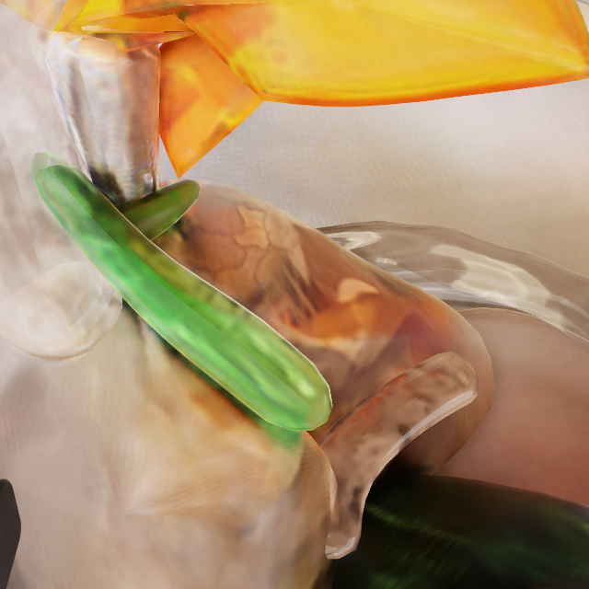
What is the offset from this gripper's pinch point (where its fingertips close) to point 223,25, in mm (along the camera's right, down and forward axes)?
(-19, -86, 46)

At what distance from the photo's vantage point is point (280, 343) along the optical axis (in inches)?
7.83

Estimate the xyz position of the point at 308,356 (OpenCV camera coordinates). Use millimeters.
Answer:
(5, 22, 251)

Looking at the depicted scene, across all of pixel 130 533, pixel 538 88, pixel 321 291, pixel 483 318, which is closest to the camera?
pixel 130 533

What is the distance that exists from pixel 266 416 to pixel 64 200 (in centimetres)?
7.8

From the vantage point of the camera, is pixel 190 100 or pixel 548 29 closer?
pixel 548 29

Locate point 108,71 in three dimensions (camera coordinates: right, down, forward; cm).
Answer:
(-4.1, -5.0, 15.7)

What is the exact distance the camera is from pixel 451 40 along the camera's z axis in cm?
14.1

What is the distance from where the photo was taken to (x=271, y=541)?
8.30 inches

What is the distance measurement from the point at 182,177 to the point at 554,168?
19.8cm

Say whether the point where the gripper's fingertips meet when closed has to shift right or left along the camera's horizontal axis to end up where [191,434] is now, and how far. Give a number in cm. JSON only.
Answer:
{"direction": "left", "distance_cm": 3.3}

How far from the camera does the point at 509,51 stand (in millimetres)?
141

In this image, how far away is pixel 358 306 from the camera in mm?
276

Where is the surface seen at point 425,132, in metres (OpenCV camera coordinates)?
(0.061, -0.075, 0.328)

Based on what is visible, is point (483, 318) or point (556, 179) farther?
point (483, 318)

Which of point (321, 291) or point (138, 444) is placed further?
point (321, 291)

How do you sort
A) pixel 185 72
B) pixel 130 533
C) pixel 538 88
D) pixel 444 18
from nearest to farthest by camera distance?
pixel 444 18 < pixel 185 72 < pixel 130 533 < pixel 538 88

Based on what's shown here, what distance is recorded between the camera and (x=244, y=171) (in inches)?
15.06

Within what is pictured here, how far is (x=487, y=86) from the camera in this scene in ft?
0.49

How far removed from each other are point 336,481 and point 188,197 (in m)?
0.11

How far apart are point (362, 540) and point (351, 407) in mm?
50

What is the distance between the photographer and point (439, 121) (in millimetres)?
320

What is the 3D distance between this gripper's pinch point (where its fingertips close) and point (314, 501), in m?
0.13

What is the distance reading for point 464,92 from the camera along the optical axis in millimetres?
151

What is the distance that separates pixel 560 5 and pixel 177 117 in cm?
9.7

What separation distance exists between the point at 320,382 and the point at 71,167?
3.48 inches

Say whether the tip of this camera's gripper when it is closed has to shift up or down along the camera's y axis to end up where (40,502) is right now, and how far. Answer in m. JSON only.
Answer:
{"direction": "down", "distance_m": 0.036}
